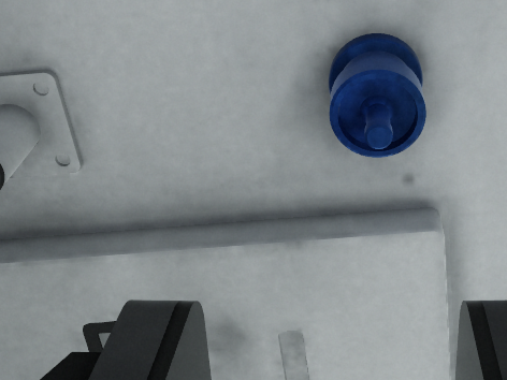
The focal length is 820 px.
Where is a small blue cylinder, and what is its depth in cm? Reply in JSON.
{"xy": [365, 81], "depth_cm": 11.3}
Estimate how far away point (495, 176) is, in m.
0.14
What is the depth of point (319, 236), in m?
0.13
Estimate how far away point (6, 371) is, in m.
0.14
